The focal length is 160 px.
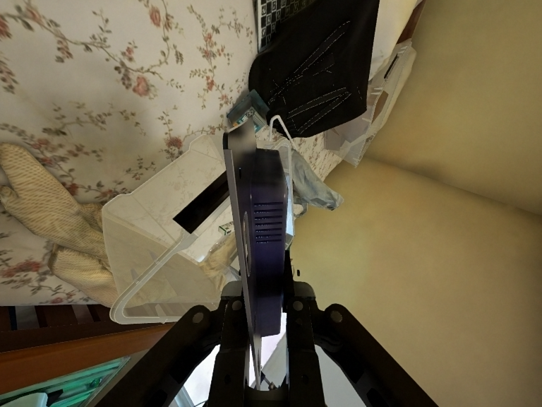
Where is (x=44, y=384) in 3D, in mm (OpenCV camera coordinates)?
(-486, 388, 353)

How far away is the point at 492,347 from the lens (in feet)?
3.37

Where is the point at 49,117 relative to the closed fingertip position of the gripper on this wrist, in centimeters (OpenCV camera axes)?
(-32.4, -17.0, 11.1)

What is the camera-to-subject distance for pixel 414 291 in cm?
123.9

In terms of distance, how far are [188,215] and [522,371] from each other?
1986mm

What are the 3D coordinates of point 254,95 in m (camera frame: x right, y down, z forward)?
(-0.047, -0.305, 0.467)

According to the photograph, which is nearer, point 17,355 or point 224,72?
point 17,355

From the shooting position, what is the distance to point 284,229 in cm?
8.8

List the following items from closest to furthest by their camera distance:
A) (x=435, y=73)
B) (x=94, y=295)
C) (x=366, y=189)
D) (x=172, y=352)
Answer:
(x=172, y=352) → (x=94, y=295) → (x=435, y=73) → (x=366, y=189)

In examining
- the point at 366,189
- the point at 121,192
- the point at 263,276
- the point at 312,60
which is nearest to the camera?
the point at 263,276

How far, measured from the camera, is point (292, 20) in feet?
1.37

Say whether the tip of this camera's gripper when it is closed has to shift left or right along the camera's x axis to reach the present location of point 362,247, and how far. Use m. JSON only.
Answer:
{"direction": "right", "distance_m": 0.816}

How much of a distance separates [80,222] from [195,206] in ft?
0.85

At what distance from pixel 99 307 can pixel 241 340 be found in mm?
652

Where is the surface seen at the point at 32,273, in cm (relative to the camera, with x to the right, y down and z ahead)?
(-45.2, 13.2, 31.3)

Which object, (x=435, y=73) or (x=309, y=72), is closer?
(x=309, y=72)

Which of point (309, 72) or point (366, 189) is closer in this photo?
point (309, 72)

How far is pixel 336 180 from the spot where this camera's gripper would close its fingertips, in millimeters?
1979

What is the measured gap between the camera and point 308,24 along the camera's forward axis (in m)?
0.39

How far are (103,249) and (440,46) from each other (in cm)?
209.7

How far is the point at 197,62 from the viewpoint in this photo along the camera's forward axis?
14.00 inches

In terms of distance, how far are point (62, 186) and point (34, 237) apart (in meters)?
0.11

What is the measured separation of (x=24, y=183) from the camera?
0.24 m

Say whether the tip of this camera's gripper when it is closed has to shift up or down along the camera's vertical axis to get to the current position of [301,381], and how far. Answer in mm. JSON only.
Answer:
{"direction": "down", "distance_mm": 21}

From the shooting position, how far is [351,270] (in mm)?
1379

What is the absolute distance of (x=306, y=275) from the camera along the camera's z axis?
55.25 inches

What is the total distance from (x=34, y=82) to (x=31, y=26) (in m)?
0.06
